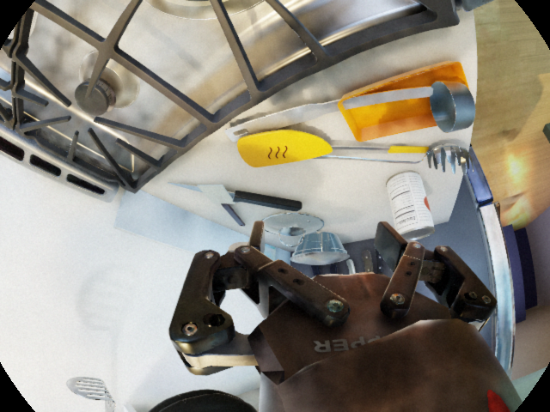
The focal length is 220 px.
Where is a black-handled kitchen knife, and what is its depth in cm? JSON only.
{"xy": [278, 204], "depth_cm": 44.8}
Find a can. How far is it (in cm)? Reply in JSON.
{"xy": [408, 187], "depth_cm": 33.1}
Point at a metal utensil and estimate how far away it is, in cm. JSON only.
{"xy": [459, 101], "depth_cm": 14.4}
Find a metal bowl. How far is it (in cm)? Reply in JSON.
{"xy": [302, 257], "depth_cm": 62.8}
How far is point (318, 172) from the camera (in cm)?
36.8
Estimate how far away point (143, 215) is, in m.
0.426
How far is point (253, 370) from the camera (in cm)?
58.1
